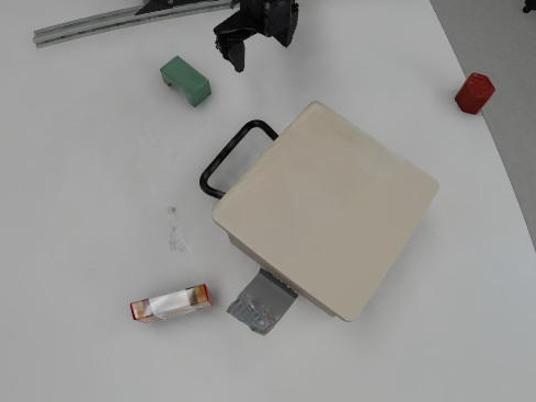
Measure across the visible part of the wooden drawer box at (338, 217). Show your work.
Real size ~ 14.7 cm
Edges: (256, 161), (397, 257)
Size in pixels = sqrt((397 - 256)**2 + (257 - 161)**2) = 171 px
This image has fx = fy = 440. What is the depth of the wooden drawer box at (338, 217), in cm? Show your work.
Distance from the camera = focal length * real size / size in pixels = 440 * 14.7 / 171 = 37.8 cm
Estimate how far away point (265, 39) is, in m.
0.573
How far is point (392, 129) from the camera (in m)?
0.533
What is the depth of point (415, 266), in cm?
46.2
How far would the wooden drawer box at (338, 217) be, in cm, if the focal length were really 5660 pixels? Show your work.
Distance from the camera = focal length * real size / size in pixels = 5660 * 14.7 / 171 = 486.6 cm
